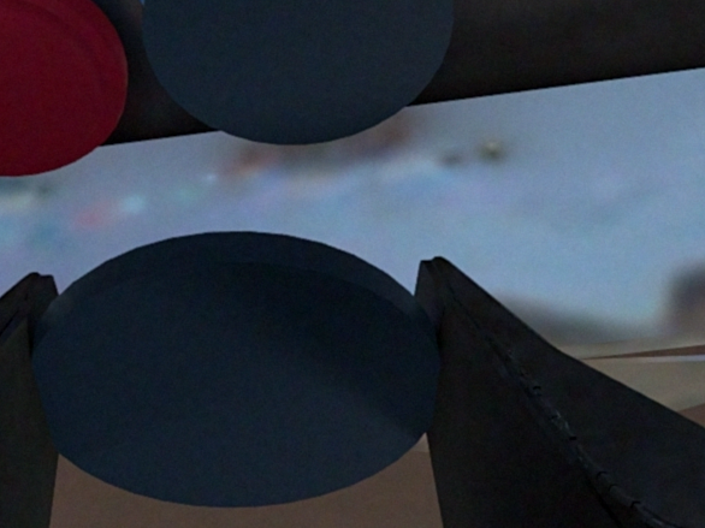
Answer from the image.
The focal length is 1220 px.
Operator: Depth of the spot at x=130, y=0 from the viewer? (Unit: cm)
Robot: 20.5
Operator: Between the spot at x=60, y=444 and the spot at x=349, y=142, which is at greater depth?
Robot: spot at x=349, y=142
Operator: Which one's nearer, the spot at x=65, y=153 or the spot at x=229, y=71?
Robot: spot at x=229, y=71
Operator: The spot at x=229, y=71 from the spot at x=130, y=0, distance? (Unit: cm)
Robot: 3.3
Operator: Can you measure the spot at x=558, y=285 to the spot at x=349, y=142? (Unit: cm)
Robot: 5.0
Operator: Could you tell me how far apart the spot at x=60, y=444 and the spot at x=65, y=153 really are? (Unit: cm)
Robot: 9.3
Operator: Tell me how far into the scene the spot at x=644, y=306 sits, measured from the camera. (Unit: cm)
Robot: 19.2
